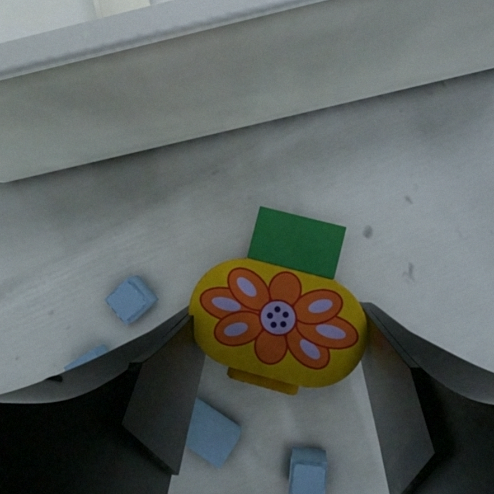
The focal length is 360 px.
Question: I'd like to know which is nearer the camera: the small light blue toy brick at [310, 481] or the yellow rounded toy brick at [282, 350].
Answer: the yellow rounded toy brick

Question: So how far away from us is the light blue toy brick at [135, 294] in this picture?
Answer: 16.4 cm

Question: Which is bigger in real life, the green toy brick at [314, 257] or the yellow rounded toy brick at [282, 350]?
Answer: the yellow rounded toy brick

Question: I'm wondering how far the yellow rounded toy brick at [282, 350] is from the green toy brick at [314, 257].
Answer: 3.4 cm

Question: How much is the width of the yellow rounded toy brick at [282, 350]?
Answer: 4.3 cm

